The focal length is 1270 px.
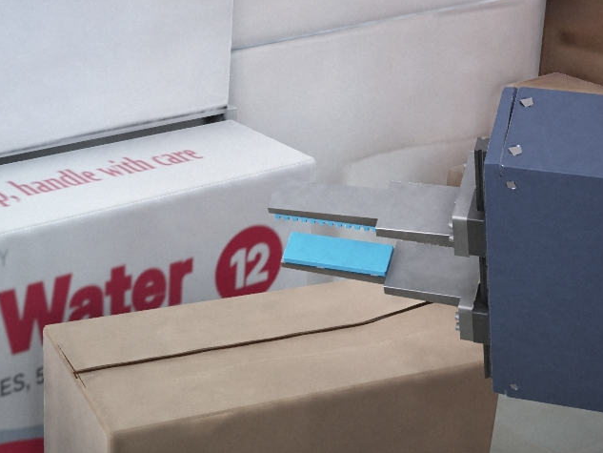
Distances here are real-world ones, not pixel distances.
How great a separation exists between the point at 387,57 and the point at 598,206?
0.523 m

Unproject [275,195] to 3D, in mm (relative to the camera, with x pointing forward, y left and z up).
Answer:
(555, 11, 13)

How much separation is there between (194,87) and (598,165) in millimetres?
397

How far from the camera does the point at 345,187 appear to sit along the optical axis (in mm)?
550

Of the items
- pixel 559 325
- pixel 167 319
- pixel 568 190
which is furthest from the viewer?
pixel 167 319

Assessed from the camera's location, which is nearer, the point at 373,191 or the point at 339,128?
the point at 373,191

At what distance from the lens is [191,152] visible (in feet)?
2.535

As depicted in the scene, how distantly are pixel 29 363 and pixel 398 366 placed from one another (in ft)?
0.661

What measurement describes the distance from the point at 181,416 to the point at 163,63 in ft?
0.929

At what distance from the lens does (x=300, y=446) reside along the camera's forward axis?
2.010ft

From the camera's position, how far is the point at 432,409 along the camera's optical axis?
0.642 meters

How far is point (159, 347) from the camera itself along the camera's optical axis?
2.072 feet

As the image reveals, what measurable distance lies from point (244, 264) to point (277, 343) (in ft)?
0.422

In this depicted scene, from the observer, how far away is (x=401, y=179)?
1.025 m

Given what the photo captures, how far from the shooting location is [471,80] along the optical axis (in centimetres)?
106.2

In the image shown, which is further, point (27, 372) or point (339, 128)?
point (339, 128)

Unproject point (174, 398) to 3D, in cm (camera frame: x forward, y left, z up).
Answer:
(59.2, 5.9, -8.0)

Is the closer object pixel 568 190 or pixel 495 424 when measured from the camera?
pixel 568 190

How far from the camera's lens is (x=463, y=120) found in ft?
3.501

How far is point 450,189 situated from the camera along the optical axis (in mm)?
539

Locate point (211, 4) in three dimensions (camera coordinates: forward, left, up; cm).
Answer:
(79.8, 5.7, 13.9)

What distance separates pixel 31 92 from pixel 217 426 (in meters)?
0.252

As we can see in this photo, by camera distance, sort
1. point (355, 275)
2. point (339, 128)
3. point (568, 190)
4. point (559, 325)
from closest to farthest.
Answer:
point (568, 190), point (559, 325), point (355, 275), point (339, 128)
